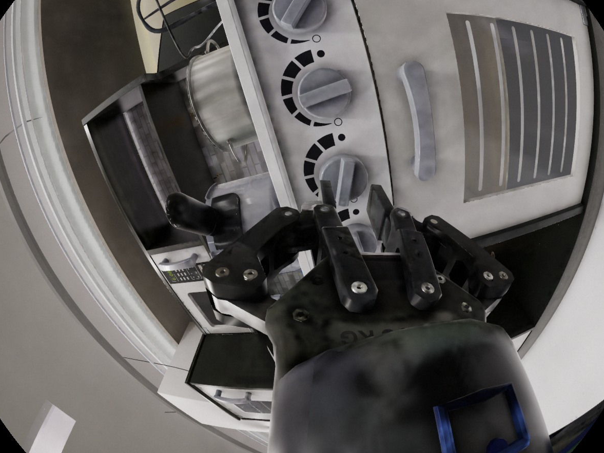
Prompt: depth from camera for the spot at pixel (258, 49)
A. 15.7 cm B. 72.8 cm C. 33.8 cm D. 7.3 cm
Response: A

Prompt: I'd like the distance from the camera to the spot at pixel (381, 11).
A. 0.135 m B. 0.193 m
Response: A

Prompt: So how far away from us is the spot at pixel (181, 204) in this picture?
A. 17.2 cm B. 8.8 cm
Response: A

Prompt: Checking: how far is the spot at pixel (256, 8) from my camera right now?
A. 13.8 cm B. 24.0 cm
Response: A

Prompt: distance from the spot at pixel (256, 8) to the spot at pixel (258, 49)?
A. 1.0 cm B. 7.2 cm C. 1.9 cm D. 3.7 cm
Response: D

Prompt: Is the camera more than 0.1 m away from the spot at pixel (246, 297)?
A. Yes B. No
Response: B

